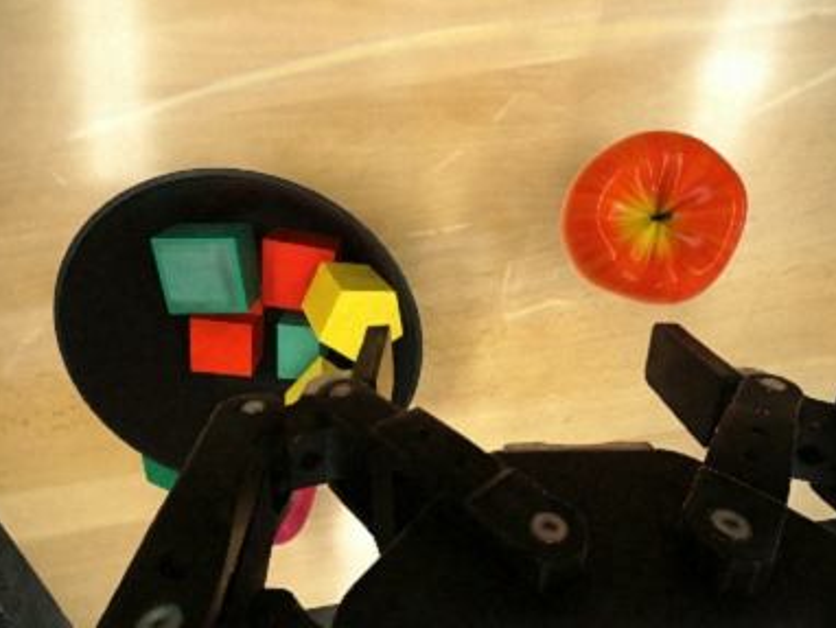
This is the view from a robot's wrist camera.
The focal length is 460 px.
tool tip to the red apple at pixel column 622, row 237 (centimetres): 7.5
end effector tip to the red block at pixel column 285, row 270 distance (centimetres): 13.3
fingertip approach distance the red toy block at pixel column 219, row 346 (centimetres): 8.3
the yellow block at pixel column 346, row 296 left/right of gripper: left
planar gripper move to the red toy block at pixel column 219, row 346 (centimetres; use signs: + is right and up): (-14.5, -4.4)
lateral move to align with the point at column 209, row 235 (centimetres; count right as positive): -13.2
